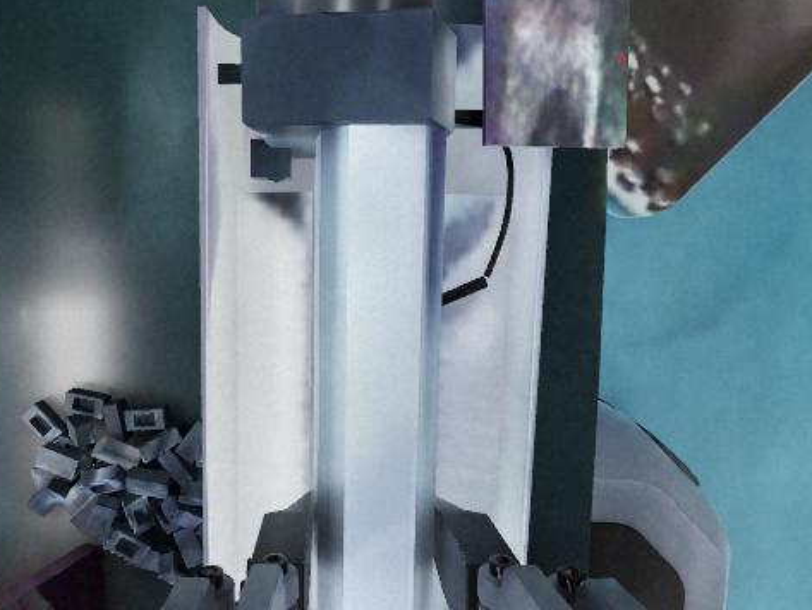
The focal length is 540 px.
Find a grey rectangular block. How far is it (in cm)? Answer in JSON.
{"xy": [102, 523], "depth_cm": 25.4}
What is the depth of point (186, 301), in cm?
26.1
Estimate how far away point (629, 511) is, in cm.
72.2
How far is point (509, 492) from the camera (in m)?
0.179
